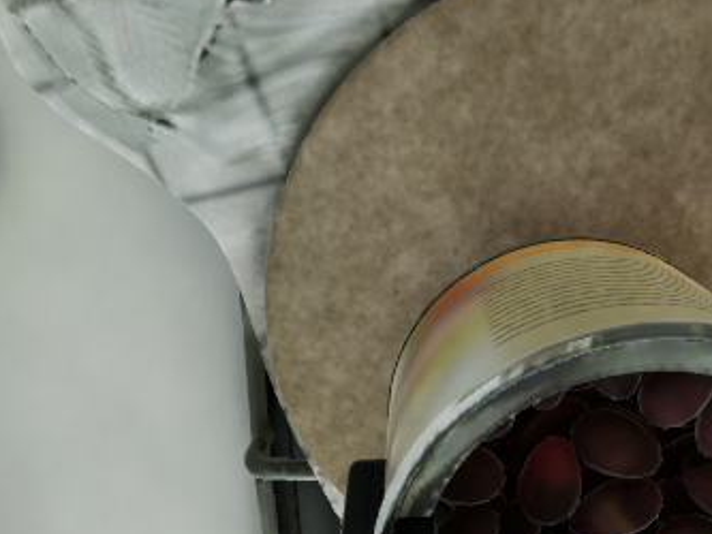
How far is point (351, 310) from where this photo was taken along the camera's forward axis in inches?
7.82

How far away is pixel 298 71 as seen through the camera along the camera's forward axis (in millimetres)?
192

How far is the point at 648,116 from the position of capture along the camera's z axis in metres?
0.180

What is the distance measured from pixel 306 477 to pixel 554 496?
12.0 centimetres

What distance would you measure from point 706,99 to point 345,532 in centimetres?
14.3

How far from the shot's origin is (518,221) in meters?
0.188

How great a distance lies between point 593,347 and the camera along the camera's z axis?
90 millimetres

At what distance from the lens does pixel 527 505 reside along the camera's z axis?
0.418ft

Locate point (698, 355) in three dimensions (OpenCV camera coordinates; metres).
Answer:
(0.047, 0.012, 0.092)

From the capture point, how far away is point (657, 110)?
17.9 centimetres

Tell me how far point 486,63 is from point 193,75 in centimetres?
7.1

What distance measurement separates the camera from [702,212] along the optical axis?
0.599 feet

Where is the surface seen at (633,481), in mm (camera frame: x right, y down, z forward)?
(54, 41, 125)

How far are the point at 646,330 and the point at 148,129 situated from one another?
0.144 m

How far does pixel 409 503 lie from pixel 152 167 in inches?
5.26

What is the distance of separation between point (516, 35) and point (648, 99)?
0.121 feet

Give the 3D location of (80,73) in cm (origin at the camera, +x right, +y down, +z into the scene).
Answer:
(-6.5, -4.4, 19.0)

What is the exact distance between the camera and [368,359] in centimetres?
20.1
